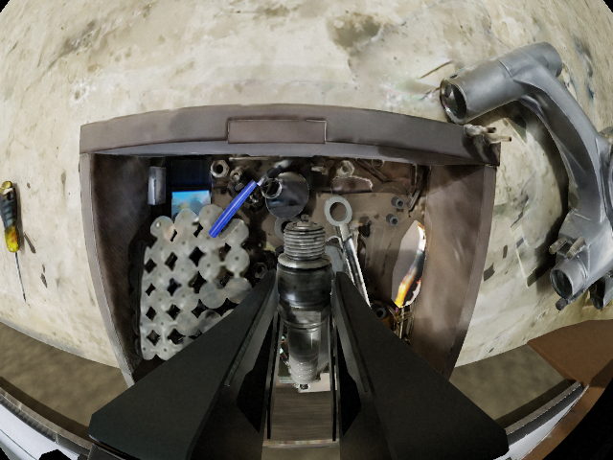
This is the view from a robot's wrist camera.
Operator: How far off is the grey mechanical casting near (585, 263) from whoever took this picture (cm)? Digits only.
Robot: 19
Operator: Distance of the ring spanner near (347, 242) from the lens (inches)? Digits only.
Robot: 9
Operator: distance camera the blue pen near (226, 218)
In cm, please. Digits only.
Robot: 18
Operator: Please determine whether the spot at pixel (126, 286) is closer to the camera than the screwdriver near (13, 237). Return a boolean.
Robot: true
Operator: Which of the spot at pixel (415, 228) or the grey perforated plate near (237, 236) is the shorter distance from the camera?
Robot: grey perforated plate near (237, 236)
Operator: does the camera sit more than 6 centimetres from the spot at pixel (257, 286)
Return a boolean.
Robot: true
